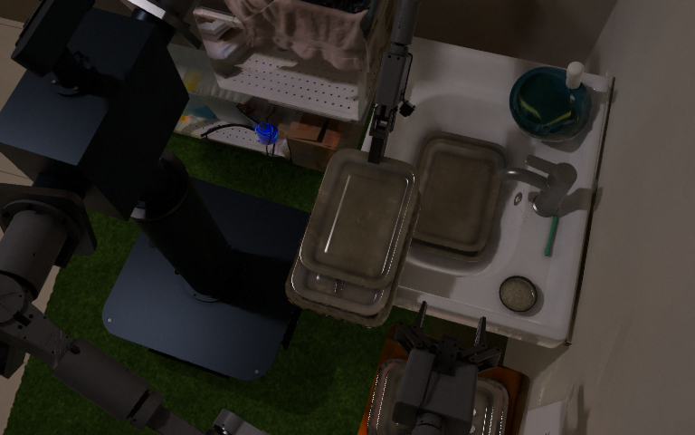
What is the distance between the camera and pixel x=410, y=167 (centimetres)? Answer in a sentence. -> The distance between the camera and pixel x=410, y=167 comes out to 127 cm.
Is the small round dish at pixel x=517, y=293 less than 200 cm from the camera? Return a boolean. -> True
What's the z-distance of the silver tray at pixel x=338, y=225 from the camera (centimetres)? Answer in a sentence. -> From the viewpoint of this photo, the silver tray at pixel x=338, y=225 is 126 cm away.
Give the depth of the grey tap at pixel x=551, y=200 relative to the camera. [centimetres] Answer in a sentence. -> Measured from the camera, the grey tap at pixel x=551, y=200 is 130 cm away.
